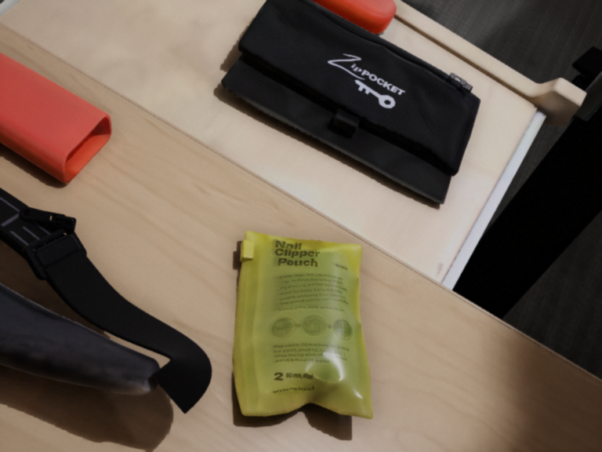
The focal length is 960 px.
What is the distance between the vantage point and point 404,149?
0.652 metres

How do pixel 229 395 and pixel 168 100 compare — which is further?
pixel 168 100

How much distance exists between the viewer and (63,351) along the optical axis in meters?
0.390

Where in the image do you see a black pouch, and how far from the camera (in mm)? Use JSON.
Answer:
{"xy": [317, 74], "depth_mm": 650}

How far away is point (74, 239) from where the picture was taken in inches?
16.95

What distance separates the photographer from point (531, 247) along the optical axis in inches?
41.69

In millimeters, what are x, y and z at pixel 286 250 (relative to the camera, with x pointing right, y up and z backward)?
(-7, -12, -477)

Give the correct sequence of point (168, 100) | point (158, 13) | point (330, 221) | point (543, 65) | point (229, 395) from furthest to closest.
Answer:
point (543, 65)
point (158, 13)
point (168, 100)
point (330, 221)
point (229, 395)

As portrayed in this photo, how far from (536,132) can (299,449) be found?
369 mm

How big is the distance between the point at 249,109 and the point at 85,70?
109 mm

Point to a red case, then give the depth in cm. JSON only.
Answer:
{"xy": [74, 122], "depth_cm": 47.7}

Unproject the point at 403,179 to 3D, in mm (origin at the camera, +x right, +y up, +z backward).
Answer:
(68, 31, -636)

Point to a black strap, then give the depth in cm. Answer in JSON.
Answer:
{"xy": [28, 336], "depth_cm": 39.0}

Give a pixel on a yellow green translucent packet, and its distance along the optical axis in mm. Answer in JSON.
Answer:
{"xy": [299, 349], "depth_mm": 440}

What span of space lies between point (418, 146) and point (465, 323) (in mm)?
180

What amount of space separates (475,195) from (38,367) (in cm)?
35.6

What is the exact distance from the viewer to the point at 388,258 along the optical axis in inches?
20.09

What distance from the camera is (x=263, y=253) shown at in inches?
18.79

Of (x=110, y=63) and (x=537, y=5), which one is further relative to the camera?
(x=537, y=5)

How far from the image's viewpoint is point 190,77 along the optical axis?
25.22 inches

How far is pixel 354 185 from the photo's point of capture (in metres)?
0.630
